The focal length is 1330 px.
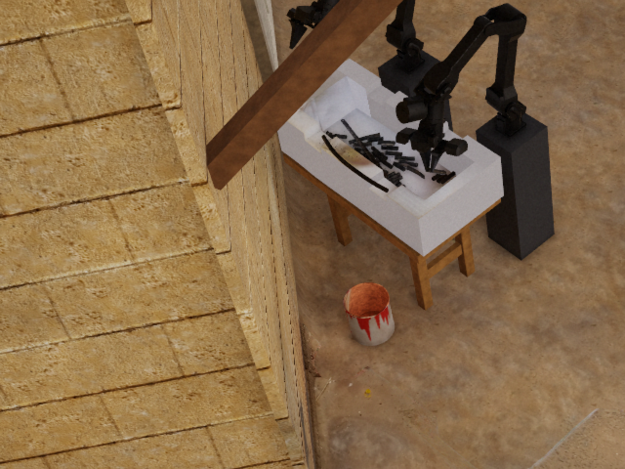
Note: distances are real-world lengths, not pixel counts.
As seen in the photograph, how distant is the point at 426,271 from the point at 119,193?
1.385 metres

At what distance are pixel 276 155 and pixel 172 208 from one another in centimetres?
156.9

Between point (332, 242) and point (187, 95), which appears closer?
point (187, 95)

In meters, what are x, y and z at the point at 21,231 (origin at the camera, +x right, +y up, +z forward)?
(-0.583, 0.007, 2.670)

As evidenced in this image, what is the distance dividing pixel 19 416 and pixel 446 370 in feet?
4.051

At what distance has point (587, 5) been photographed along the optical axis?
4.664m

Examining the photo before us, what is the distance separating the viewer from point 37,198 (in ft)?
8.557

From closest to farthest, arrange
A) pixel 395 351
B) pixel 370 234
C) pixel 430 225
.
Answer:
pixel 430 225 → pixel 395 351 → pixel 370 234

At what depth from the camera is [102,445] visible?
3.242 m

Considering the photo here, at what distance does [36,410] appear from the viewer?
122.67 inches

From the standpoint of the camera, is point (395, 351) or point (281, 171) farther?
point (281, 171)

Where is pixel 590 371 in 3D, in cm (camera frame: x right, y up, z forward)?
(76.4, -37.7, 365.9)

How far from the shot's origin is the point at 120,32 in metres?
2.329

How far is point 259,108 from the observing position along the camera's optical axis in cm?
252.2

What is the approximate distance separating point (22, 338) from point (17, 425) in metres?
0.330

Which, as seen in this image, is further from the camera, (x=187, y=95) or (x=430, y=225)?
(x=430, y=225)

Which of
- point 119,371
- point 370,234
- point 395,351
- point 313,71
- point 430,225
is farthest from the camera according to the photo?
point 370,234

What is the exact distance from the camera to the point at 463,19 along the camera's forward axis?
473.5 centimetres

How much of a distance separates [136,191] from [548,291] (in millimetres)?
1637

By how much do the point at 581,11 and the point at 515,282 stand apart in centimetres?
123.1

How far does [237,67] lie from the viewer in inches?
139.22

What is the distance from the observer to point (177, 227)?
2.703 m

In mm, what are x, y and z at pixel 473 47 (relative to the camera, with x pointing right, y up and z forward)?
(410, 477, 3395)
